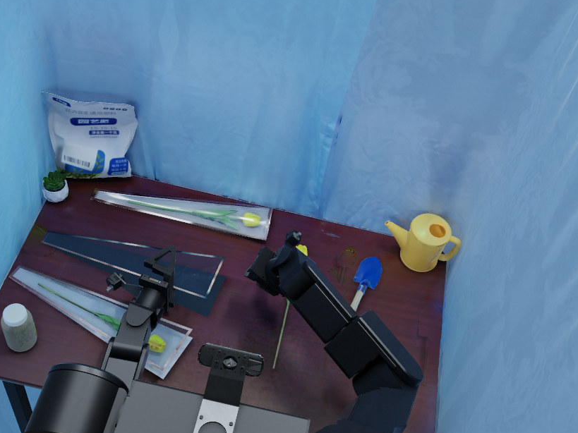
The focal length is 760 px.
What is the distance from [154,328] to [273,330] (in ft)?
0.907

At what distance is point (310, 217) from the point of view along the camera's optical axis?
1955 millimetres

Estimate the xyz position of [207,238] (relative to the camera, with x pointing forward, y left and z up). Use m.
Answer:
(1.873, 0.199, -0.053)

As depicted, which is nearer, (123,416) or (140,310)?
(123,416)

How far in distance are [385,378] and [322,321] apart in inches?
6.43

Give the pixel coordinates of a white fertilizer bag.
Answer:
(100,131)

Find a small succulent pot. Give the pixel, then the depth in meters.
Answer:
[58,181], 1.839 meters

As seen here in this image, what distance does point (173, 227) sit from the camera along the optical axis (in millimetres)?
1879

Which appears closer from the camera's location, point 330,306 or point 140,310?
point 330,306

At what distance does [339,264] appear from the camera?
73.83 inches

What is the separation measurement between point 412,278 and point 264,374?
460 mm

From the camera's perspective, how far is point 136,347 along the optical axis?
1.520m

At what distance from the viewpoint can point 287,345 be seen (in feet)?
5.636

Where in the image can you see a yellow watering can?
[427,245]

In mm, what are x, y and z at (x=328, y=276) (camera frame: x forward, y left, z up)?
(1850, -97, -145)

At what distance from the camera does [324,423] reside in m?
1.615

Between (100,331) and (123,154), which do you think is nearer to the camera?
(100,331)

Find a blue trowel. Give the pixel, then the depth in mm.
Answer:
(364, 277), 1856 mm

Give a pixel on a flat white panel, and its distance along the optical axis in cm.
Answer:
[89,306], 169.1 cm

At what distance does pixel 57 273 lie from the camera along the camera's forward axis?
5.763 ft

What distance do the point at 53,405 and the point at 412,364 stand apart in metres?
0.673

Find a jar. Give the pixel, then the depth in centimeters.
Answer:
(19,343), 159.1 centimeters

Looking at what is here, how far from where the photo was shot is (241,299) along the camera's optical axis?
177.7cm
